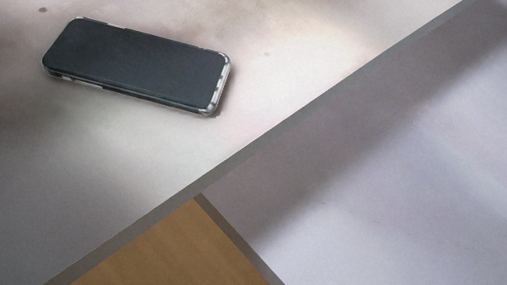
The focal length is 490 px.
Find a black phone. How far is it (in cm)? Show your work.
Pixel: (193, 68)
Endpoints: (52, 41), (223, 87)
Span in pixels = √((223 - 52)² + (87 - 41)²) = 177 px
Actual span ≈ 14.1 cm
Depth = focal length × actual span / span in pixels = 490 × 14.1 / 177 = 39.0 cm
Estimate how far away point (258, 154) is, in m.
0.49
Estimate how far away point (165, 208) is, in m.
0.34
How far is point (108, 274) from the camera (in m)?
0.95
